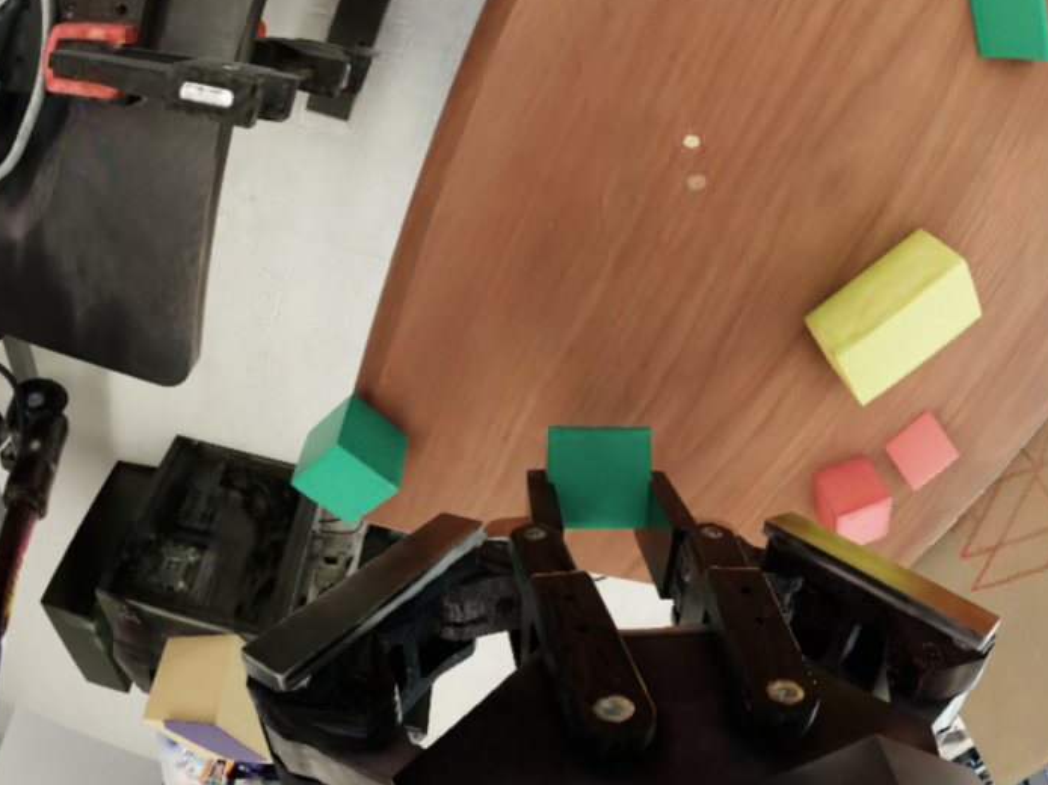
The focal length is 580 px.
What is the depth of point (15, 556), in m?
0.18
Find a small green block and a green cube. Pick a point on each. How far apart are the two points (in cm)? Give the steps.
Small green block: pixel (588, 471), depth ~ 15.9 cm
Green cube: pixel (349, 488), depth ~ 20.1 cm
Difference across the image ~ 7.9 cm
Depth difference = 20.1 - 15.9 = 4.2 cm
Straight-line distance = sqrt(difference across the image**2 + depth difference**2) = sqrt(7.9**2 + 4.2**2) = 8.9 cm
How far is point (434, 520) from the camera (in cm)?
12.1
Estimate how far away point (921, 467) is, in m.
0.23
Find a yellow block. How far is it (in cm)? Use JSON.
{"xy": [933, 299], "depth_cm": 15.7}
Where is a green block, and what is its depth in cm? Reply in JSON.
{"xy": [1018, 3], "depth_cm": 10.1}
